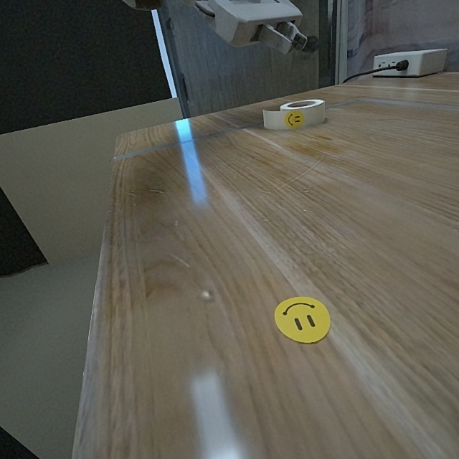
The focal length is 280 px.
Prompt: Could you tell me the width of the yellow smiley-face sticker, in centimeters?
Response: 2.5

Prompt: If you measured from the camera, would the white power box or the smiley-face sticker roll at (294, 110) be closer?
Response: smiley-face sticker roll

